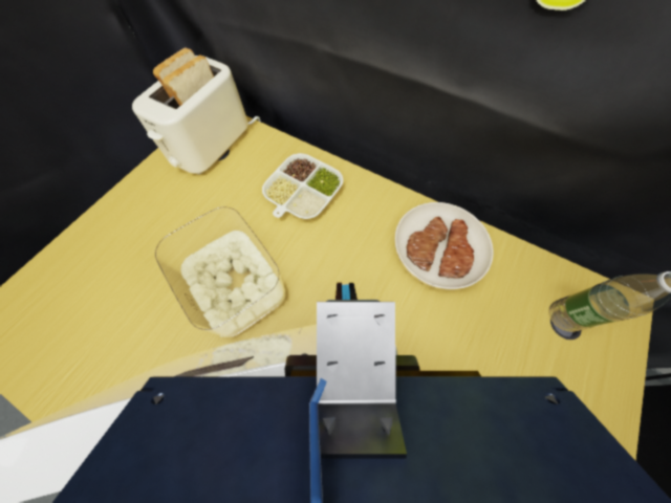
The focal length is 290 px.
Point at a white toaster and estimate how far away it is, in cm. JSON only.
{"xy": [216, 111], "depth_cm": 67.5}
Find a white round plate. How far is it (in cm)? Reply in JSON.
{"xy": [414, 218], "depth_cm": 67.7}
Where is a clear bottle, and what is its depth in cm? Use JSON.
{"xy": [641, 288], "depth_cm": 42.2}
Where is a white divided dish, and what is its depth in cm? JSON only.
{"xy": [303, 187], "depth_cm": 70.3}
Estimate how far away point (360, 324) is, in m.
0.100
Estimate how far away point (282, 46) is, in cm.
71.1
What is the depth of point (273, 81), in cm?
79.5
